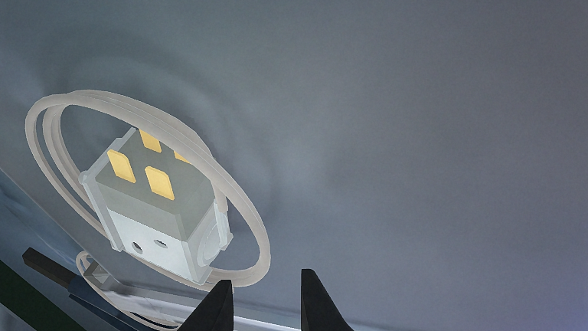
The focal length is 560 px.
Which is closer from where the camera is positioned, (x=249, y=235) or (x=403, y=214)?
(x=403, y=214)

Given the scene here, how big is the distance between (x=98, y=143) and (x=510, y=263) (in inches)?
5.41

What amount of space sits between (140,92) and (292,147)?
4.8 cm

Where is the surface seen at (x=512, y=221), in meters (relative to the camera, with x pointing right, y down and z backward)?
(0.051, 0.013, -0.130)

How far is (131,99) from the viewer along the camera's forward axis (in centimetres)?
14.5

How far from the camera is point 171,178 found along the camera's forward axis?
16.1cm

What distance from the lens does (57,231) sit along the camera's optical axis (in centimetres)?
40.8

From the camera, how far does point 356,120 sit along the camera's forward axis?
0.129m

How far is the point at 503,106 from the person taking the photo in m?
0.108

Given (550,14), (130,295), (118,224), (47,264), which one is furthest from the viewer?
(47,264)

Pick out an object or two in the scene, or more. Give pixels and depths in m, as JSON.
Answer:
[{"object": "boxy electrical component", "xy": [168, 198], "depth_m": 0.157}]

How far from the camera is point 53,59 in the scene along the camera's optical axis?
16.8 centimetres

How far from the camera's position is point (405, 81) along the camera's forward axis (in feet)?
0.375

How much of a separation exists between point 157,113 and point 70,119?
64 mm

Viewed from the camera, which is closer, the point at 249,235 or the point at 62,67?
the point at 62,67

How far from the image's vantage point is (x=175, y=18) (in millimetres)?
131

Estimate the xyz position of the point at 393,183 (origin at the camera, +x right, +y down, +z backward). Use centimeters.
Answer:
(2.5, 0.4, -14.0)
